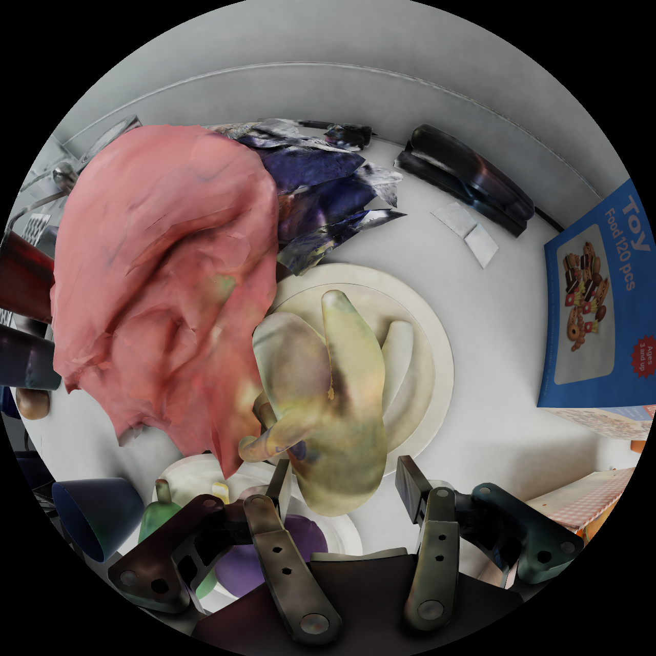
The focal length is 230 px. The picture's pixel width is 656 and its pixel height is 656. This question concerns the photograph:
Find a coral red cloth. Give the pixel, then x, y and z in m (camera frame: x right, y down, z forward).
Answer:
(163,220), at (-0.082, -0.054, 0.087)

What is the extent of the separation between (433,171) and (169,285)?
0.271 meters

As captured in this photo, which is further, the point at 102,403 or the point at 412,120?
the point at 412,120

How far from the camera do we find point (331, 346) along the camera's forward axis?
9.6 cm

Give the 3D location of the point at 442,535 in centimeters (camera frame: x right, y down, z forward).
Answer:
(3.5, 6.3, 4.5)

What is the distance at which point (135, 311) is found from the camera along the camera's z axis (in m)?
0.100

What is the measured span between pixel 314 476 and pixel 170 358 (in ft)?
0.361

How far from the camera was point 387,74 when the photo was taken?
130mm

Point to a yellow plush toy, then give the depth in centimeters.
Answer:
(339, 388), 9.5 centimeters

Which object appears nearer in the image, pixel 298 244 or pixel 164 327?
pixel 164 327

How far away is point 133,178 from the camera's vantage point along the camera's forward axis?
9.5cm

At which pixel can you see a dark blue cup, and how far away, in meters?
[121,490], 0.115 meters

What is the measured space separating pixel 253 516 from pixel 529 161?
38.2cm

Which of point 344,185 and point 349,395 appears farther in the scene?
point 344,185

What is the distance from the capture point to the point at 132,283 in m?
0.087

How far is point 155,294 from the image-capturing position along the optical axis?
4.14 inches

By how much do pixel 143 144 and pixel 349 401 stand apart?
0.756 feet

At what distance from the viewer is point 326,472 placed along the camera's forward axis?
9.1cm

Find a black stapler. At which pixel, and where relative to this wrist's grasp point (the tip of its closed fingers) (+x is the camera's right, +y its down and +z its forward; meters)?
(425, 145), offset (0.089, -0.269, 0.052)

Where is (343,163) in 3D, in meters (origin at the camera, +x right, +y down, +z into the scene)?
(0.013, -0.133, 0.156)

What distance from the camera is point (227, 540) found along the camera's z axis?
59 millimetres
